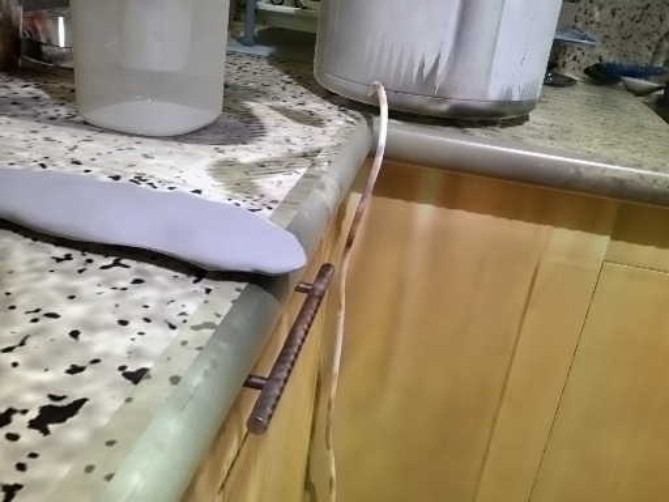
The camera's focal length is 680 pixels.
<question>Depth of the pale lavender-grey slab at pixel [247, 249] from the viewer?</question>
<answer>333 millimetres, roughly.</answer>
<question>From where this photo was taken, how far away is the spot at [238, 348]?</question>
<answer>Its depth is about 295 millimetres.</answer>
<question>Distance of the spot at [137, 310] from the lens?</question>
<answer>Close to 300 millimetres.</answer>
<question>between the spot at [212, 447] and the spot at [106, 379] which is further from camera</question>
<answer>I think the spot at [212, 447].</answer>
<question>Distance of the spot at [264, 149] from the lens?</question>
<answer>It's roughly 543 millimetres from the lens.</answer>
<question>distance from the pale lavender-grey slab at pixel [247, 249] to the spot at [238, 348]?</question>
<answer>Around 57 millimetres, point to point.</answer>
<question>Looking at this photo, what's the depth of the spot at [318, 232]?</question>
<answer>Close to 440 millimetres.</answer>
<question>What's the depth of the spot at [152, 170] in this frame?</question>
<answer>Looks like 467 millimetres.</answer>
